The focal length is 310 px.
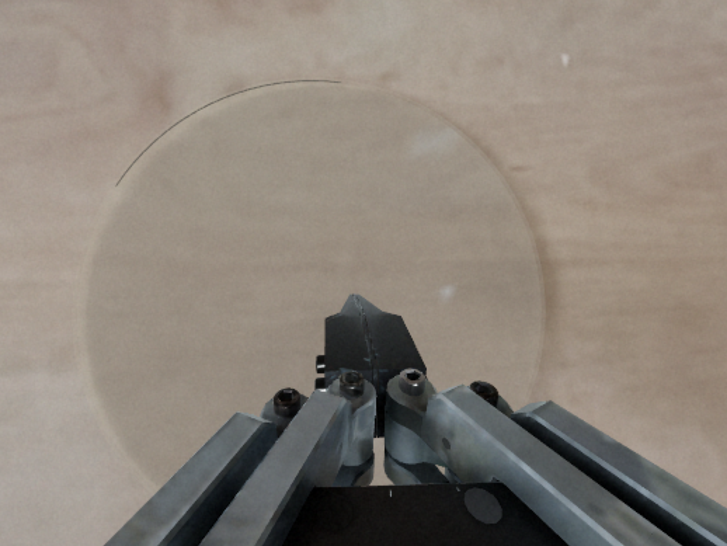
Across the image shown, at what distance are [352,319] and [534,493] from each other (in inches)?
2.38

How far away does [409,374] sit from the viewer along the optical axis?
66mm

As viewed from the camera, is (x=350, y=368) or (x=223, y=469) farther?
(x=350, y=368)

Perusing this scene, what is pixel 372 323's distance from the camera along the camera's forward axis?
3.66 inches

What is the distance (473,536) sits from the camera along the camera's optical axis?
3.9 centimetres

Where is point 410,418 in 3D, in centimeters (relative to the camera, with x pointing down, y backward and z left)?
(3.1, -6.1, -0.8)

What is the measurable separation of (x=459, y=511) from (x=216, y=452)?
0.033 m

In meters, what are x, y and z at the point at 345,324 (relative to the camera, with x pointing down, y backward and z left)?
(0.019, -0.091, 0.006)

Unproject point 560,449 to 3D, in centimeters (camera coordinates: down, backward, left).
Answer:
(2.7, -4.8, -2.8)

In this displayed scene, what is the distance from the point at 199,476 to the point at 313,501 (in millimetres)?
15

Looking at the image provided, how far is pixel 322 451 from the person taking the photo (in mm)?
44

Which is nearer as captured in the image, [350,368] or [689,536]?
[689,536]

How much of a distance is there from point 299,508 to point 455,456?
0.088ft

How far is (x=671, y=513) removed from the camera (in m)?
0.038

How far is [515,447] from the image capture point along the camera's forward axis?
4.5 cm

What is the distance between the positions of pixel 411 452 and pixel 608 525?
36 millimetres

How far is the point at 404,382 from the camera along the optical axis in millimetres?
63

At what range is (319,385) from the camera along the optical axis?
3.06 inches

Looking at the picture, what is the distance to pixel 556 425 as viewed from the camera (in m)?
0.049

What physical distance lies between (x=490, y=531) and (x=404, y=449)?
0.088 feet
